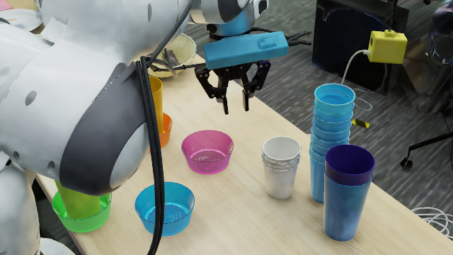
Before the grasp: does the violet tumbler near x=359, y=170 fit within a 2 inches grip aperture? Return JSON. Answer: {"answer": false}
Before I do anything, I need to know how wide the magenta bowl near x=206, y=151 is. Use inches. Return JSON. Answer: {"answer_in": 4.4}
